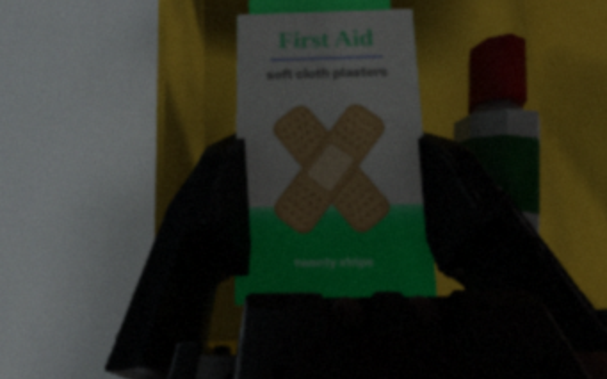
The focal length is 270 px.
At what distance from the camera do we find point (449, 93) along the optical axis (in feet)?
0.50

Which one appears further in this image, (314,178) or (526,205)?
(526,205)

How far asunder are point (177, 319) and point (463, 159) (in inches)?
3.12

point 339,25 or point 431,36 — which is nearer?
point 339,25

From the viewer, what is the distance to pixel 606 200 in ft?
0.41

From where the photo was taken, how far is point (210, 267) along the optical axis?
6.3cm

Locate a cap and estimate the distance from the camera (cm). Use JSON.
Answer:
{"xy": [492, 68], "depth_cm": 12.8}

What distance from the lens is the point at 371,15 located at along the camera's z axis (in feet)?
0.32

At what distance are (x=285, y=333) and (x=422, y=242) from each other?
7.2cm

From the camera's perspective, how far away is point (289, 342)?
28mm

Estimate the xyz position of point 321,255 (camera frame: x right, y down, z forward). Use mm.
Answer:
(5, 21, 87)

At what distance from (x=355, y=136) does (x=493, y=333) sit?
71mm

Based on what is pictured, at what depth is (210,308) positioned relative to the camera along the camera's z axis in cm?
6.2

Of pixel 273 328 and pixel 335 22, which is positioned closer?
pixel 273 328

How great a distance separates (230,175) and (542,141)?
17.2cm

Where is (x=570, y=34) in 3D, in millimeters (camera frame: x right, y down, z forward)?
(131, -77, 136)

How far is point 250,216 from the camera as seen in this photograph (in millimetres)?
88

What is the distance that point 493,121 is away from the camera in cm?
12.0
